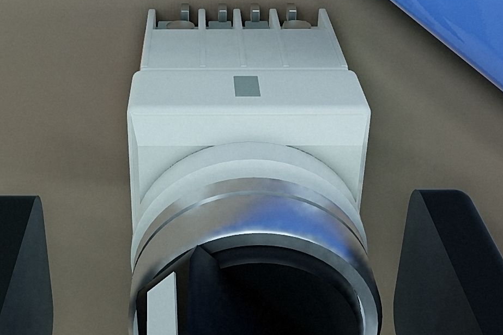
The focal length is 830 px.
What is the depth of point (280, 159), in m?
0.097
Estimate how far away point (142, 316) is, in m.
0.082
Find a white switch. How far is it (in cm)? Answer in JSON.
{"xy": [210, 310], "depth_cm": 7.9}
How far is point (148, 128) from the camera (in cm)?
10.1
